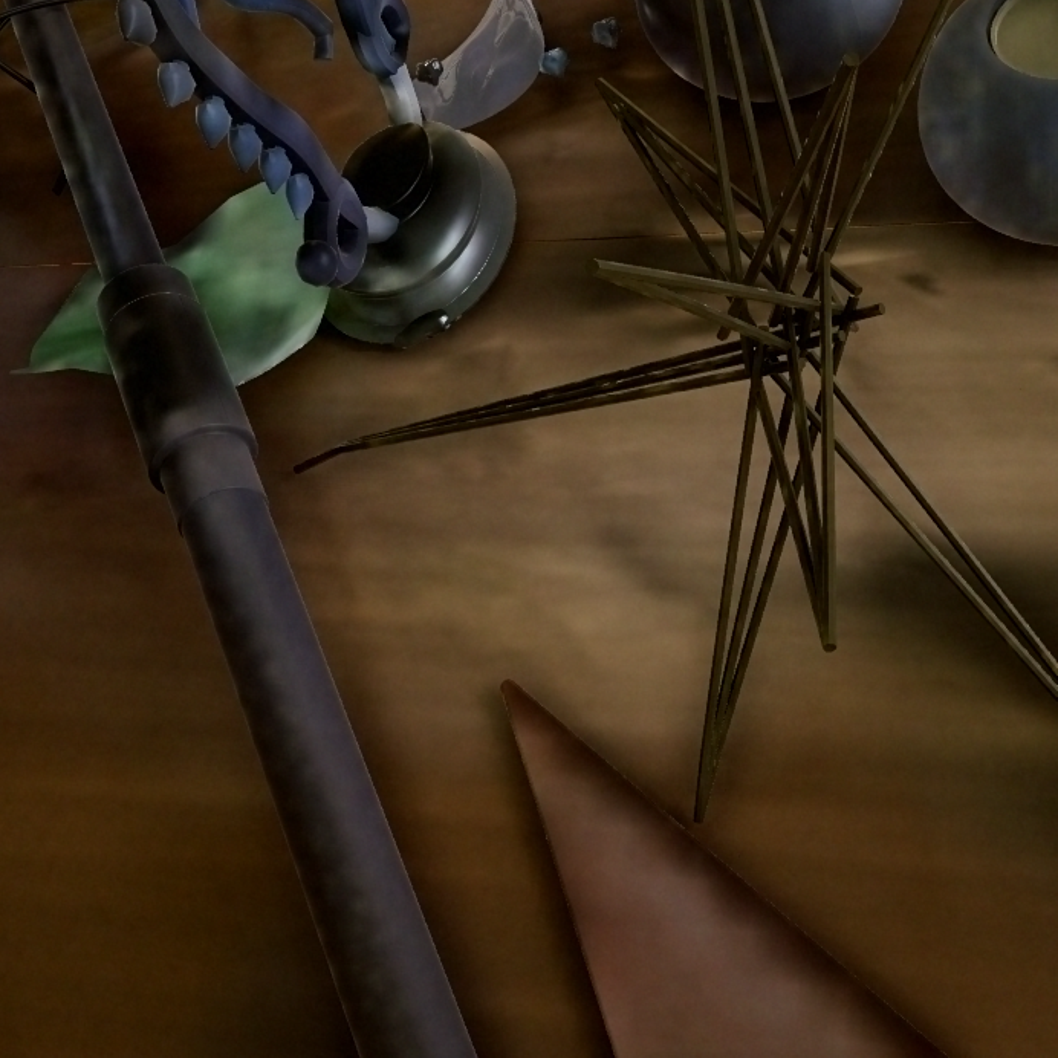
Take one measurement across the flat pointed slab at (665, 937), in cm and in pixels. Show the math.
True size ≈ 4.2 cm
Endpoints: (601, 1013), (727, 867)
Size in the image = √((727 - 601)² + (1013 - 867)²) = 193 px
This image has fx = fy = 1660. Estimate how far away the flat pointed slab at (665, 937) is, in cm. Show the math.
Distance = focal length × true size / size in the image = 1660 × 4.2 / 193 = 36.1 cm
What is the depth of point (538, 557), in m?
0.431
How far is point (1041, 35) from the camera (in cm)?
40.0
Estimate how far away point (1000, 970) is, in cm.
34.0
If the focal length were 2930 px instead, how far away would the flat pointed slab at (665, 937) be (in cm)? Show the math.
Distance = focal length × true size / size in the image = 2930 × 4.2 / 193 = 63.8 cm
